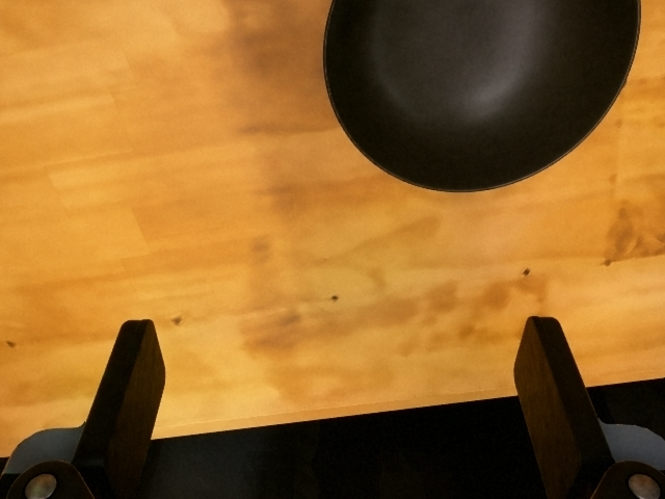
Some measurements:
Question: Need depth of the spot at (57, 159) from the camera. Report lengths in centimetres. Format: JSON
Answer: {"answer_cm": 44.5}

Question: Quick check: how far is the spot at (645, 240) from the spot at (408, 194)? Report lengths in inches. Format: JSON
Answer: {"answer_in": 7.7}

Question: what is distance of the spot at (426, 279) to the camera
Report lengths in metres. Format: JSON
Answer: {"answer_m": 0.510}

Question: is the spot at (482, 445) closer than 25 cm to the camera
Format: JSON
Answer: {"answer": false}

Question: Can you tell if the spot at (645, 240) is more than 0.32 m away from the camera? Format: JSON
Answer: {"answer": true}

